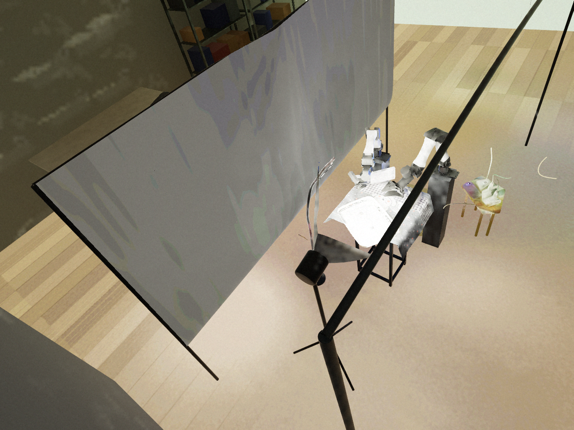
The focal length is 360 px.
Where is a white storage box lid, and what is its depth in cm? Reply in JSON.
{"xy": [367, 217], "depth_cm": 237.2}
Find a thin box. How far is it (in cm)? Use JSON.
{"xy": [381, 176], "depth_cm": 255.0}
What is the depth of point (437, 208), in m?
2.706
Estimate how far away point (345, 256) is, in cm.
210.7
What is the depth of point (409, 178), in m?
2.299
